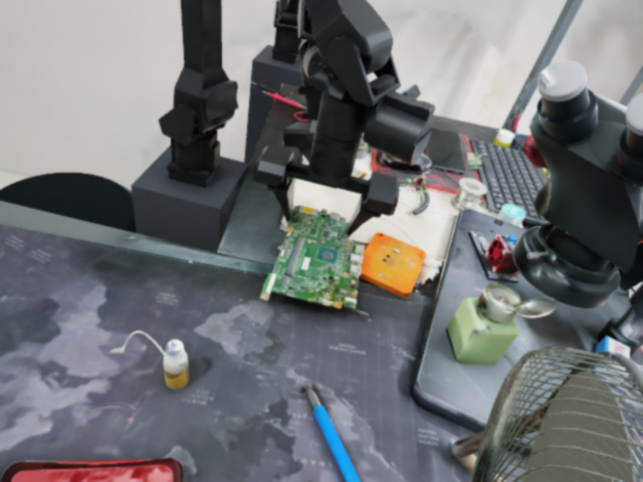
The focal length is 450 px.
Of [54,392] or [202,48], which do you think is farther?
[202,48]

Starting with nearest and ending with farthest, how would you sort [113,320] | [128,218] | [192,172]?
1. [113,320]
2. [192,172]
3. [128,218]

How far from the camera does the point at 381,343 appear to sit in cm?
53.0

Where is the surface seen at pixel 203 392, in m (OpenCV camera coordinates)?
(-0.117, 0.150, 0.444)

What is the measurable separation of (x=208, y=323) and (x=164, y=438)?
0.13 metres

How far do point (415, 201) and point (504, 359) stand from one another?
33.6 cm

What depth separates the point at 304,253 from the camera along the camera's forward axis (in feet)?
1.91

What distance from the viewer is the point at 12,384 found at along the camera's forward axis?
1.365 feet

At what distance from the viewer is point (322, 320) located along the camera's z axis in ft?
1.77

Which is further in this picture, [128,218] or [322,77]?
[128,218]

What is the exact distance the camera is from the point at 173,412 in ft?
1.39

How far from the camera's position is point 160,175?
706 millimetres

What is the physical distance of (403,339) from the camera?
0.54 m

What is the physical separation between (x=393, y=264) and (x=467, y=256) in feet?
0.38

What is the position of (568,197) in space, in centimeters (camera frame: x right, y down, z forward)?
(21.8, -3.9, 39.5)

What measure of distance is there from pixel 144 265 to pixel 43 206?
2.014 feet

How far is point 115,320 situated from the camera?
487mm

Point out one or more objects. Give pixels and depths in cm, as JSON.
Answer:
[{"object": "red fan", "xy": [491, 247], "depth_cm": 64.7}, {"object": "electric fan", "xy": [560, 451], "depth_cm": 29.4}, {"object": "green liquid dispenser bottle", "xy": [475, 342], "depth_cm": 47.8}, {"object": "green circuit board", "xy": [303, 274], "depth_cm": 55.3}, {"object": "small amber bottle", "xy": [177, 380], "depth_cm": 42.9}]
